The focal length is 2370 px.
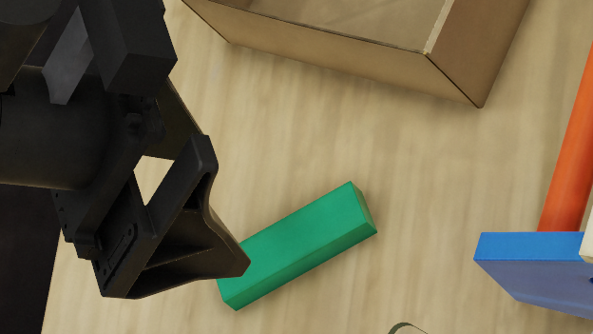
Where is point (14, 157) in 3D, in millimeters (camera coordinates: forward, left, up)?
(1097, 131, 4)

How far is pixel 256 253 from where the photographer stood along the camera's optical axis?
4.162ft

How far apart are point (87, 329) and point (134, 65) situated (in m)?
0.308

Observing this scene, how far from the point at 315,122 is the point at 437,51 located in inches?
4.72

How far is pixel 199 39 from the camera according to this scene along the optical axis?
1.368m

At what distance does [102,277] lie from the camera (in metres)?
1.146

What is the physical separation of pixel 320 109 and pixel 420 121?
63 mm

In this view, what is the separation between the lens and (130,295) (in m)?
1.148

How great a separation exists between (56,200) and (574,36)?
0.953ft

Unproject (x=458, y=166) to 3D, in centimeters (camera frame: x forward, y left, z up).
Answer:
(125.1, -8.6, 0.0)

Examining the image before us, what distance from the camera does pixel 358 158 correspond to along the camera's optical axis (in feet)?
4.208

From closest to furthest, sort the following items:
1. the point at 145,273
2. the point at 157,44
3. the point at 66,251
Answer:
the point at 157,44 < the point at 145,273 < the point at 66,251

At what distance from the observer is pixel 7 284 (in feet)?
7.758

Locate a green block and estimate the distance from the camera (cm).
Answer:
[285, 252], 126.0 cm

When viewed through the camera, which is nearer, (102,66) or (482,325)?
(102,66)

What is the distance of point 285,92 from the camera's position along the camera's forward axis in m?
1.324

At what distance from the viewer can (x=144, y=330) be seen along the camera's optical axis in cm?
130.0

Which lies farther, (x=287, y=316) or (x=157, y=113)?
(x=287, y=316)
